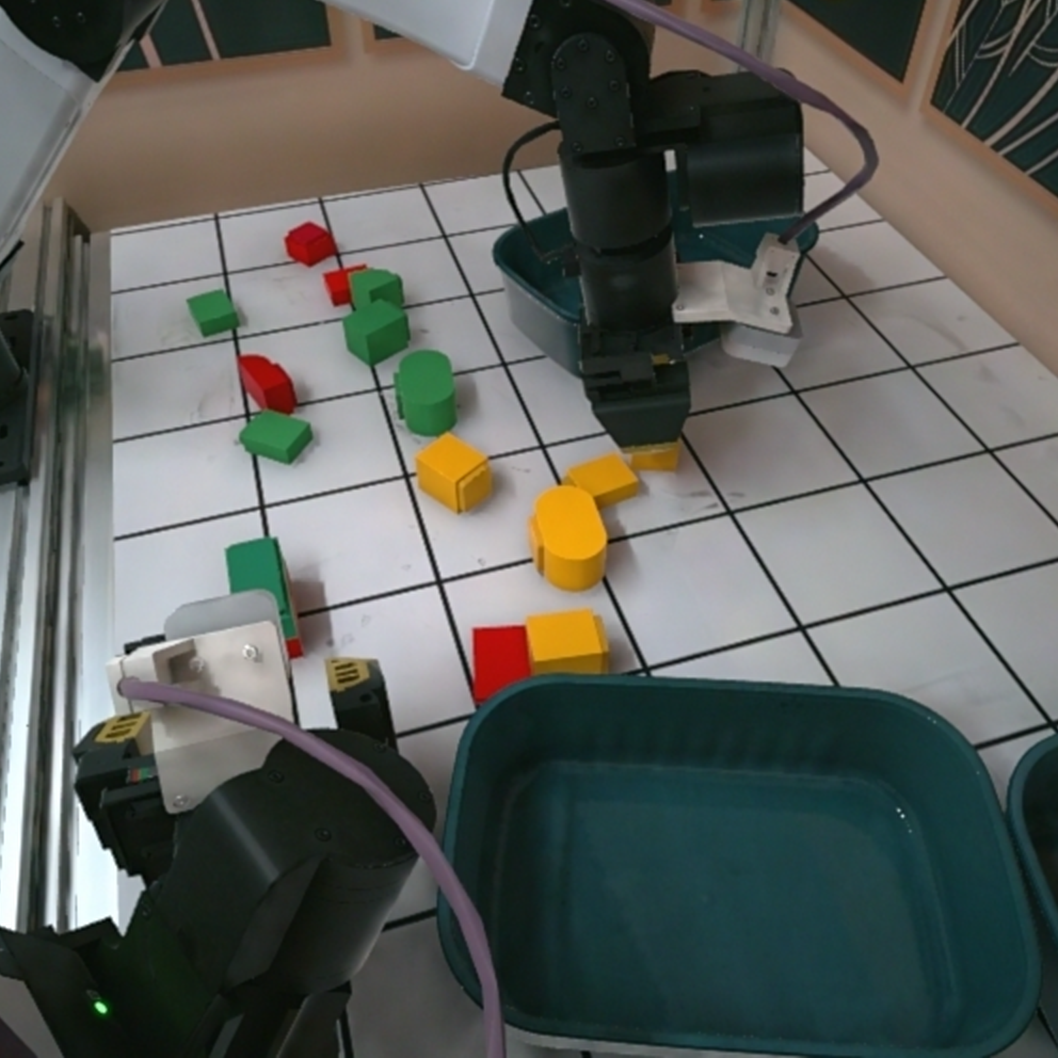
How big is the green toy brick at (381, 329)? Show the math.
Real size ~ 5.6 cm
Endpoints: (346, 347), (408, 316)
Size in pixels = sqrt((408 - 346)**2 + (347 - 316)**2) = 69 px
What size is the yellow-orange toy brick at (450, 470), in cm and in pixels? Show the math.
Real size ~ 5.3 cm
Endpoints: (421, 451), (487, 496)
Size in pixels = sqrt((487 - 421)**2 + (496 - 451)**2) = 80 px
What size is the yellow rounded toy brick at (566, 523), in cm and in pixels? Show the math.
Real size ~ 6.9 cm
Endpoints: (566, 485), (566, 590)
Size in pixels = 590 - 485 = 105 px
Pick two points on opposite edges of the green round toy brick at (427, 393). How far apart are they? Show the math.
Real size ~ 4.4 cm
Endpoints: (395, 396), (455, 391)
Size in pixels = sqrt((455 - 395)**2 + (396 - 391)**2) = 60 px
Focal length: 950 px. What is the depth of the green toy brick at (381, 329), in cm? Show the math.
Depth = focal length * real size / size in pixels = 950 * 5.6 / 69 = 77.1 cm
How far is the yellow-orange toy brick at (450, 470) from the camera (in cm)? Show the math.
Depth = focal length * real size / size in pixels = 950 * 5.3 / 80 = 62.9 cm
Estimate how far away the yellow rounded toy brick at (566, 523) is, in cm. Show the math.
Depth = focal length * real size / size in pixels = 950 * 6.9 / 105 = 62.4 cm
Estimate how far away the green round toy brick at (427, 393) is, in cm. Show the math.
Depth = focal length * real size / size in pixels = 950 * 4.4 / 60 = 69.7 cm
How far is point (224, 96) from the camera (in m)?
0.926
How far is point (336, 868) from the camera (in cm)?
27.2
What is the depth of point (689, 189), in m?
0.492
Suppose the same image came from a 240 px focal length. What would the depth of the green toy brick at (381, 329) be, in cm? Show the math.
Depth = focal length * real size / size in pixels = 240 * 5.6 / 69 = 19.5 cm
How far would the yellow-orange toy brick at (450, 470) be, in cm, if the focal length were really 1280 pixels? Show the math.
Depth = focal length * real size / size in pixels = 1280 * 5.3 / 80 = 84.8 cm
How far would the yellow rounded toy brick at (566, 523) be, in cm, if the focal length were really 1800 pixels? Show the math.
Depth = focal length * real size / size in pixels = 1800 * 6.9 / 105 = 118.3 cm
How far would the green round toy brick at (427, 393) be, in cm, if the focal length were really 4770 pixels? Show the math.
Depth = focal length * real size / size in pixels = 4770 * 4.4 / 60 = 349.8 cm
